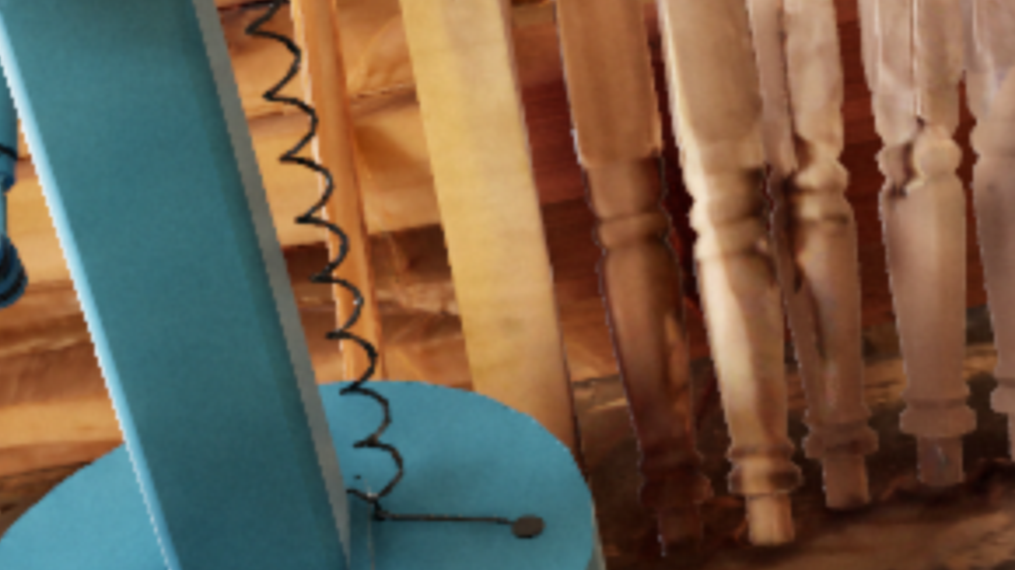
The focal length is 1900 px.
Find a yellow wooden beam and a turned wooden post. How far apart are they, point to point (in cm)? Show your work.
Yellow wooden beam: at (498, 194), depth ≈ 191.4 cm
Turned wooden post: at (733, 99), depth ≈ 191.3 cm
Difference in the image plane ≈ 25.5 cm
Depth difference = 191.4 − 191.3 = 0.1 cm
Total distance = √(difference in the image plane² + depth difference²) = √(25.5² + 0.1²) = 25.5 cm
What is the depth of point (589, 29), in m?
1.918
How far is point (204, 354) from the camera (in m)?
1.434
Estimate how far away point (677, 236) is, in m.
2.124
